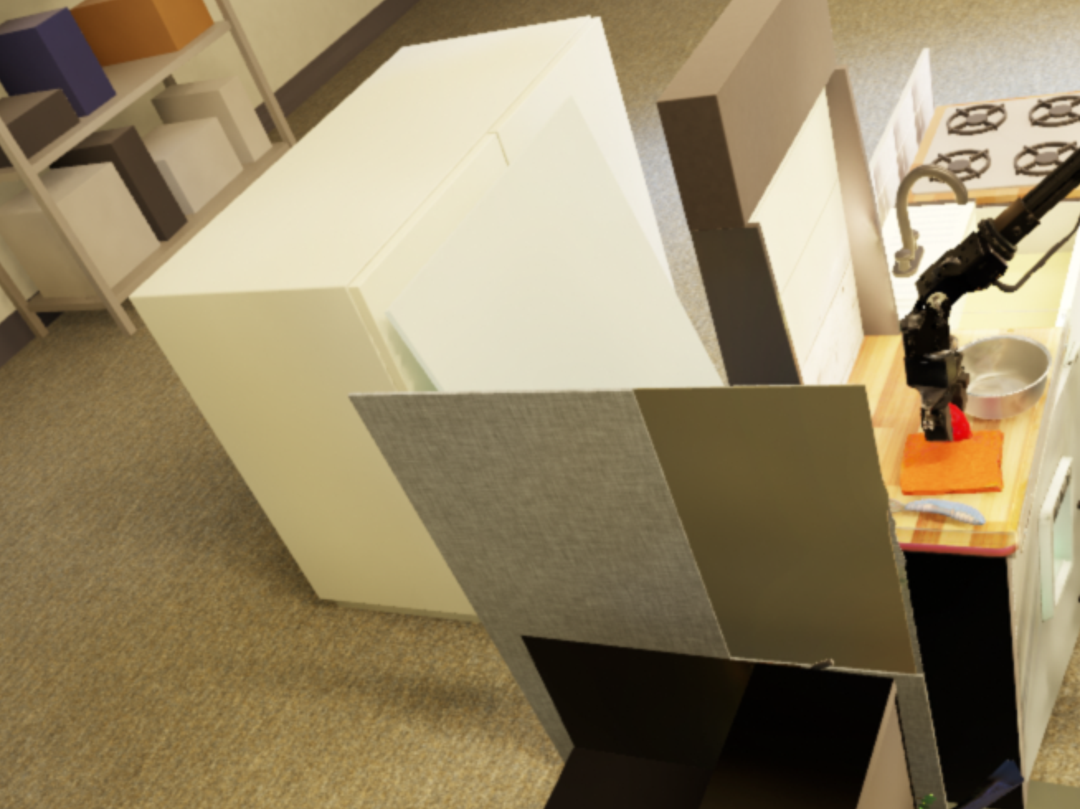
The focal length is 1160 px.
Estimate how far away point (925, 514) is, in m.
1.239
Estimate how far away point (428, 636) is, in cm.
213.5
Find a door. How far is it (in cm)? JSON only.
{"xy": [1062, 570], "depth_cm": 148.5}
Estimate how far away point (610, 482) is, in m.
1.245
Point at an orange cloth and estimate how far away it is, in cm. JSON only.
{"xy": [937, 464], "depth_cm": 127.7}
